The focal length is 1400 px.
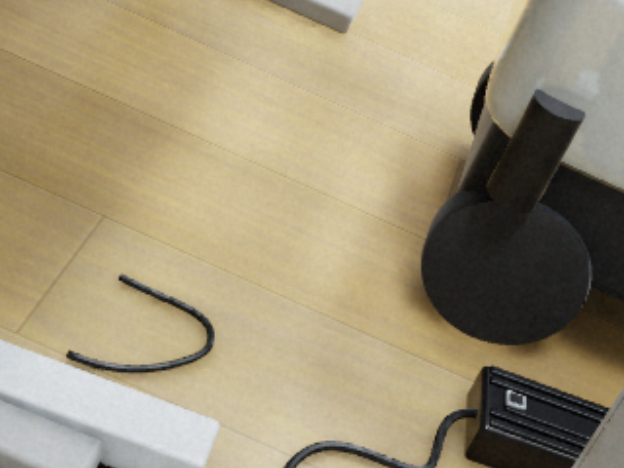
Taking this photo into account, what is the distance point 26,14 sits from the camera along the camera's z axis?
154.5cm

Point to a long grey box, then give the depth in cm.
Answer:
(6, 375), 102.7 cm

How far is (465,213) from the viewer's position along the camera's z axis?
1279 millimetres

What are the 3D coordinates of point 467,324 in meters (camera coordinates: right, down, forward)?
(0.148, 0.087, 1.335)

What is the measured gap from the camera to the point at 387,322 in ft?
4.327

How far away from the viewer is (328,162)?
151.8cm

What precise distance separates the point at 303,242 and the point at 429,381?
0.663 ft

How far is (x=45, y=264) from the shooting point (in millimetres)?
1211

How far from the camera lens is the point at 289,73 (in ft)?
5.423

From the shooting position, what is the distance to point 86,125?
1.409 m

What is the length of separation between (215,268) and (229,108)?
29.7cm

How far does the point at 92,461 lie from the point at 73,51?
0.635 metres

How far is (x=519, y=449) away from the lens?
1181 millimetres

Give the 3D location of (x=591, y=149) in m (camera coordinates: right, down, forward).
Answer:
(0.243, -0.074, 1.213)
